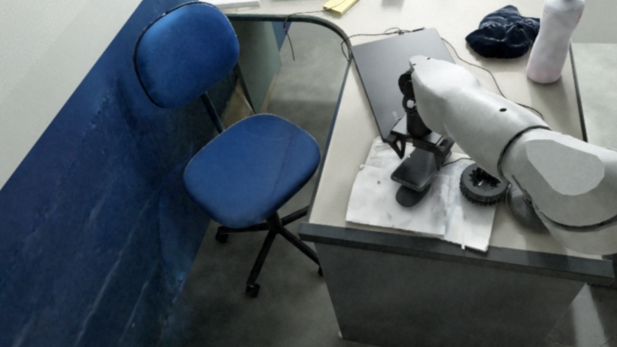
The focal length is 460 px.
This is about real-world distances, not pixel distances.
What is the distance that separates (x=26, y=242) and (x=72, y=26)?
21.01 inches

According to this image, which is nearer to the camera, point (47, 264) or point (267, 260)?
point (47, 264)

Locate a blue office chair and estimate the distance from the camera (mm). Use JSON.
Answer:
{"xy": [177, 66], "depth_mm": 1376}

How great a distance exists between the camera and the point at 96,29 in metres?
1.231

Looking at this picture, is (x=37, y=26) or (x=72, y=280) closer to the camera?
(x=37, y=26)

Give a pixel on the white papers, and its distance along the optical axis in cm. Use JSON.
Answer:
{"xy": [222, 0], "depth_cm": 161.5}

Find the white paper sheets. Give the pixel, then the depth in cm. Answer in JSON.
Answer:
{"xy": [379, 206], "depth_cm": 102.8}

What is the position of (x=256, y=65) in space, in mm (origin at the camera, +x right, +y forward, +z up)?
(-247, 2179, 511)

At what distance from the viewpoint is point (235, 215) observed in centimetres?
135.2

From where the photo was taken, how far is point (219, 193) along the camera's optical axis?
1410mm

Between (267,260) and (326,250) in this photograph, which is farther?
(267,260)

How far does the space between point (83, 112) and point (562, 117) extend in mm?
1204

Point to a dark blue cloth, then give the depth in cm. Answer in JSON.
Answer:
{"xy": [514, 38], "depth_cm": 123.1}

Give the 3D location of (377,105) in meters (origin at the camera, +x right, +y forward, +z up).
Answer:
(0.179, 1.197, 0.177)

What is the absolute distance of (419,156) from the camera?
3.504 ft

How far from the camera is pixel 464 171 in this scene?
1007 mm

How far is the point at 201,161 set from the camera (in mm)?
1511

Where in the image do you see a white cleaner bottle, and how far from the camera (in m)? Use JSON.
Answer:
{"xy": [561, 22], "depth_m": 1.032}

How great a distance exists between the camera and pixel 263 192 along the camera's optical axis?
1379 mm

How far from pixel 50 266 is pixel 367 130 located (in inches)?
33.93

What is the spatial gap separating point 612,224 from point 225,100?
170.8 cm

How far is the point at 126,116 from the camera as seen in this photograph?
1.384 m
